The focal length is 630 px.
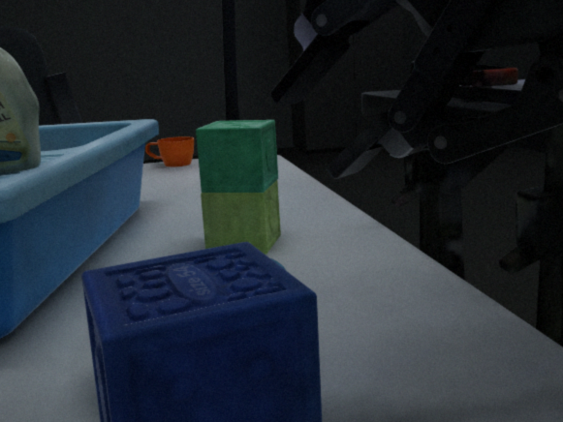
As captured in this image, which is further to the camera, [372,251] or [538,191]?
[372,251]

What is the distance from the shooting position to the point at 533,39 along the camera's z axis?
0.696 feet

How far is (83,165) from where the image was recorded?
46.5cm

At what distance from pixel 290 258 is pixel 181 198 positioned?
268 mm

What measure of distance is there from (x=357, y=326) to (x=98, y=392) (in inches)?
8.60

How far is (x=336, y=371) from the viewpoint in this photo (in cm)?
33.9

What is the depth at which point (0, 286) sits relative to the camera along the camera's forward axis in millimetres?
384

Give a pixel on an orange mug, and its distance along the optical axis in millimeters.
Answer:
[172,157], 946 millimeters

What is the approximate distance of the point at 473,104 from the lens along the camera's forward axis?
559 millimetres

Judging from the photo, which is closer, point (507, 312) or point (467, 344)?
point (467, 344)

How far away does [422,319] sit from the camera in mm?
393

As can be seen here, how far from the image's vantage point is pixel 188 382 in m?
0.154

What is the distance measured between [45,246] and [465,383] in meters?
0.287

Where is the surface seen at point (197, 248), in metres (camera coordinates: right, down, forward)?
(-0.074, 0.033, 0.560)

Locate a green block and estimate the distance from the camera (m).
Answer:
(245, 153), 0.514 m

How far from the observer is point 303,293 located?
0.162 m

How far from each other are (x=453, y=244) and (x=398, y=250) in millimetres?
108

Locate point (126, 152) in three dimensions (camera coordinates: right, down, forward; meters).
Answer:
(-0.139, -0.053, 0.571)

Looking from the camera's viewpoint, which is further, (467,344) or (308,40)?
(467,344)
